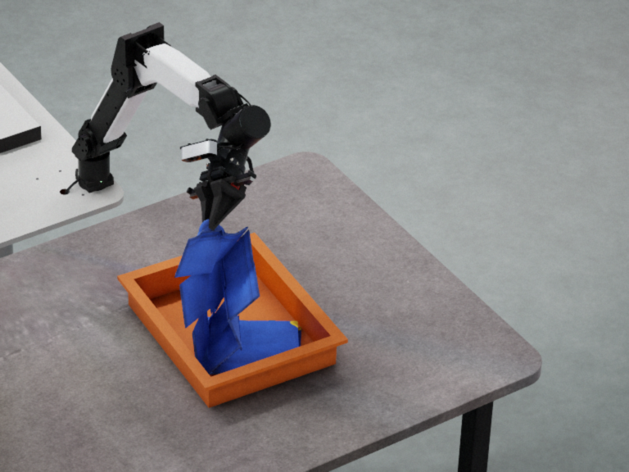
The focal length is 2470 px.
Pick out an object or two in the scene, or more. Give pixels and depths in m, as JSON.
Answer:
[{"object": "shirt", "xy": [218, 279], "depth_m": 4.322}]

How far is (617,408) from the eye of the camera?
5436 millimetres

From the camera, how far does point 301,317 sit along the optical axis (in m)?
4.432

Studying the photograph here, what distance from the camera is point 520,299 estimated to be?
5.728 m

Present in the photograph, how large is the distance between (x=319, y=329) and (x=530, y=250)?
1589mm

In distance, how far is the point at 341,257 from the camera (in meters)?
4.618

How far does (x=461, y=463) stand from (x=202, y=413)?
564mm

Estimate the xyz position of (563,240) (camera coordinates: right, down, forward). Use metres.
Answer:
(0.596, 0.011, 5.910)

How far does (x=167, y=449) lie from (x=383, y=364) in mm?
439

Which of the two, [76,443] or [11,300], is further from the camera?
[11,300]

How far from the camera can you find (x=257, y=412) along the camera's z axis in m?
4.269

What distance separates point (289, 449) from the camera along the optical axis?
13.770 feet

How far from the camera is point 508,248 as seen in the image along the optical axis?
19.289ft

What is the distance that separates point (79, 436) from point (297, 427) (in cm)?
37.2

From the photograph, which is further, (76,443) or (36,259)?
(36,259)

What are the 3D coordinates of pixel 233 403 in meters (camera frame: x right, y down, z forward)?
(-0.140, 0.290, 4.286)

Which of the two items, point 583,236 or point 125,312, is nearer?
point 125,312

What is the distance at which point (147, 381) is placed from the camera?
4.326m
